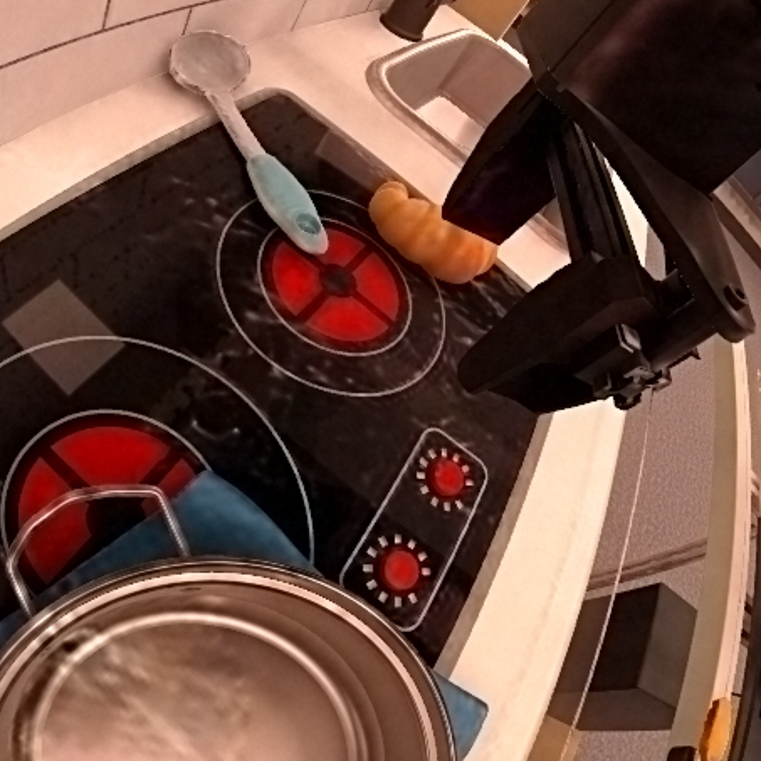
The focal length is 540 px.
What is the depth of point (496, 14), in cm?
45.0
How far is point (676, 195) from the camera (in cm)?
8.3
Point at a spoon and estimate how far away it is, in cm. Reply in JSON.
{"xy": [217, 76], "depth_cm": 23.1}
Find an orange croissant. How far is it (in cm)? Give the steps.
Position in the image: (390, 205)
Endpoints: (373, 196), (482, 273)
Span in the image = √((482 - 373)² + (273 - 196)²) = 133 px
True span ≈ 5.5 cm
Distance from the camera = focal length · true span / span in the image = 540 · 5.5 / 133 = 22.3 cm
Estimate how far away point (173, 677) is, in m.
0.096
